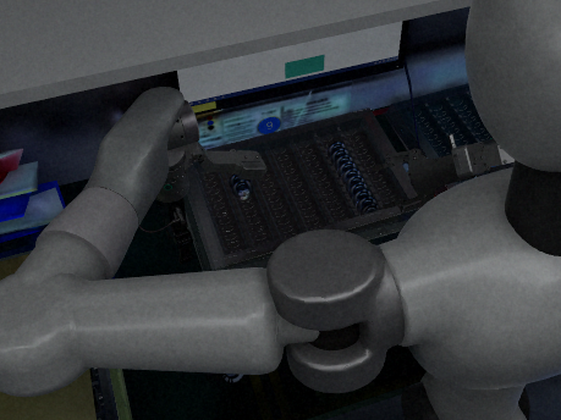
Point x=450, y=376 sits 74.4 cm from the camera.
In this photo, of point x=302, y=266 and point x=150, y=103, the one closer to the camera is point x=302, y=266.
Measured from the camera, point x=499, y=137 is 61.3 cm away.
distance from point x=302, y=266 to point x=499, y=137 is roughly 21.0 cm
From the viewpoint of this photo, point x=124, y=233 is 81.6 cm away.
